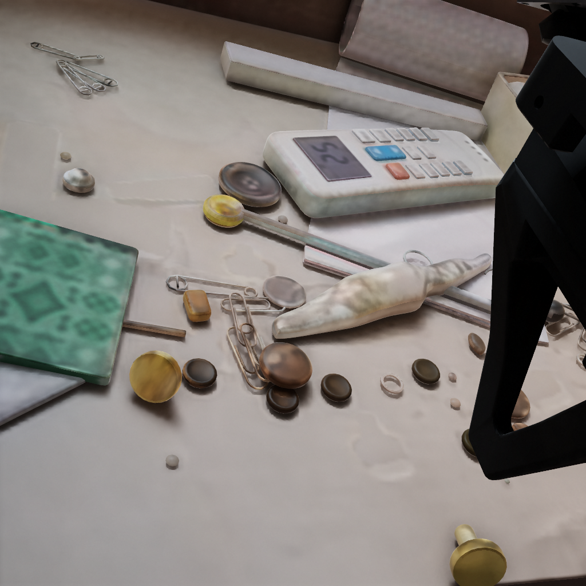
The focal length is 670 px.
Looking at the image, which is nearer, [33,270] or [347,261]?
[33,270]

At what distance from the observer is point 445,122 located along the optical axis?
44.2 cm

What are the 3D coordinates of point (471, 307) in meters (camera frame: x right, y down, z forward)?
(0.085, 0.007, 0.318)

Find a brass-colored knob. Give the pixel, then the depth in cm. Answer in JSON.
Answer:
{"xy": [488, 566], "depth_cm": 21.1}

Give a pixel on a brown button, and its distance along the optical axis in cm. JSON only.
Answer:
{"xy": [290, 361], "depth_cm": 25.1}

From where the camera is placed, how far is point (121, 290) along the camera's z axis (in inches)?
9.93

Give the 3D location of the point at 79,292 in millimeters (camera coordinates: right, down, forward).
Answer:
(-78, 0, 244)

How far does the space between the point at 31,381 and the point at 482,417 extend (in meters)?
0.140

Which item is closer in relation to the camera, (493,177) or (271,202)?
(271,202)

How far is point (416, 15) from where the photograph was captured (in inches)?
17.91

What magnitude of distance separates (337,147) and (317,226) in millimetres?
52

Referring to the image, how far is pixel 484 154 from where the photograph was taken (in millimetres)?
410

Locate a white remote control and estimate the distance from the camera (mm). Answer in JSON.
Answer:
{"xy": [327, 184], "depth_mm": 328}

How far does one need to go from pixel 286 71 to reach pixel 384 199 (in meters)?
0.119

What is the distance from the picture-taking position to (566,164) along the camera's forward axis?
13.3 cm

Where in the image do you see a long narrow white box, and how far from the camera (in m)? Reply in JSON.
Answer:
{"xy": [248, 74], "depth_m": 0.405}

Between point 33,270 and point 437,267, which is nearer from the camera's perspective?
point 33,270

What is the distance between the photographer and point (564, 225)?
0.131 m

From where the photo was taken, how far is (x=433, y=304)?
31.3 cm

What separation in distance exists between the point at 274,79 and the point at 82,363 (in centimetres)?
24.8

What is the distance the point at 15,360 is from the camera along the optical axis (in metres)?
0.217
